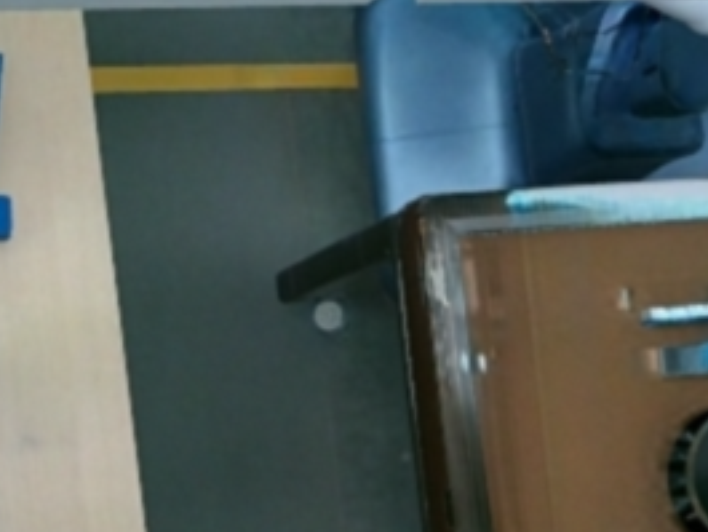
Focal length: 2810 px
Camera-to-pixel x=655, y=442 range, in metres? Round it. 4.5 m.
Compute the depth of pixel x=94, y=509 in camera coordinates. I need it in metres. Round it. 4.2 m.
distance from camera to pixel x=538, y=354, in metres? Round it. 4.4 m.
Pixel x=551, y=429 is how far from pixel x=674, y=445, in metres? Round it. 0.2 m.
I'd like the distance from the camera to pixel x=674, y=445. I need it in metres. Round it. 4.5 m.
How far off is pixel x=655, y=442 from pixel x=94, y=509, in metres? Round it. 0.9 m.
